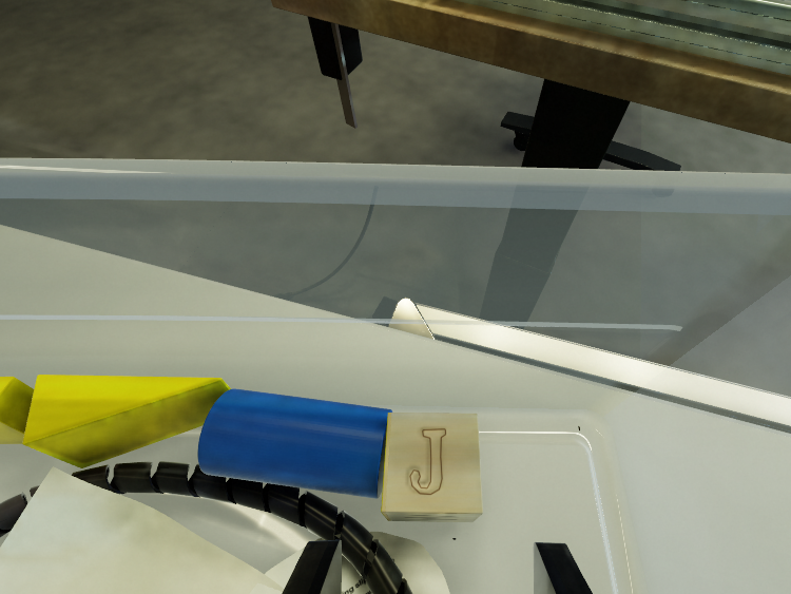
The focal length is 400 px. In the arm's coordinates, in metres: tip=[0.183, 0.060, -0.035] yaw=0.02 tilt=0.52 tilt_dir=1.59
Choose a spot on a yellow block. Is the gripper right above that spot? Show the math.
Yellow block: at (83, 438)
Going straight down, the gripper lands at: (433, 562)
Gap right in the picture ≈ -0.119 m
Gap up in the picture ≈ 0.035 m
Picture right, in the arm's axes = (cos(yaw), sin(yaw)) = (cos(0.02), sin(0.02)) = (1.000, 0.020)
Picture up, in the arm's axes = (-sin(yaw), cos(yaw)) = (-0.020, 1.000)
Move = gap right × picture right + gap up × picture up = -0.119 × (1.000, 0.020) + 0.035 × (-0.020, 1.000) = (-0.120, 0.033) m
Goal = tip + move = (0.183, 0.060) + (-0.120, 0.033) = (0.063, 0.093) m
Length of the move = √((-0.120)² + 0.033²) = 0.124 m
Lined up (within 0.02 m)? 0.124 ≥ 0.02, so no
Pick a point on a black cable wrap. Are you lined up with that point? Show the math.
Black cable wrap: at (280, 497)
Going straight down, the gripper lands at: (433, 562)
Gap right in the picture ≈ -0.053 m
Gap up in the picture ≈ 0.019 m
Picture right, in the arm's axes = (cos(yaw), sin(yaw)) = (cos(0.02), sin(0.02)) = (1.000, 0.020)
Picture up, in the arm's axes = (-sin(yaw), cos(yaw)) = (-0.020, 1.000)
Move = gap right × picture right + gap up × picture up = -0.053 × (1.000, 0.020) + 0.019 × (-0.020, 1.000) = (-0.053, 0.018) m
Goal = tip + move = (0.183, 0.060) + (-0.053, 0.018) = (0.130, 0.078) m
Length of the move = √((-0.053)² + 0.018²) = 0.056 m
Lined up (within 0.02 m)? 0.056 ≥ 0.02, so no
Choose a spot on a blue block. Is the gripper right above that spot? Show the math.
Blue block: at (275, 454)
Going straight down, the gripper lands at: (433, 562)
Gap right in the picture ≈ -0.050 m
Gap up in the picture ≈ 0.030 m
Picture right, in the arm's axes = (cos(yaw), sin(yaw)) = (cos(0.02), sin(0.02)) = (1.000, 0.020)
Picture up, in the arm's axes = (-sin(yaw), cos(yaw)) = (-0.020, 1.000)
Move = gap right × picture right + gap up × picture up = -0.050 × (1.000, 0.020) + 0.030 × (-0.020, 1.000) = (-0.051, 0.029) m
Goal = tip + move = (0.183, 0.060) + (-0.051, 0.029) = (0.132, 0.089) m
Length of the move = √((-0.051)² + 0.029²) = 0.059 m
Lined up (within 0.02 m)? 0.059 ≥ 0.02, so no
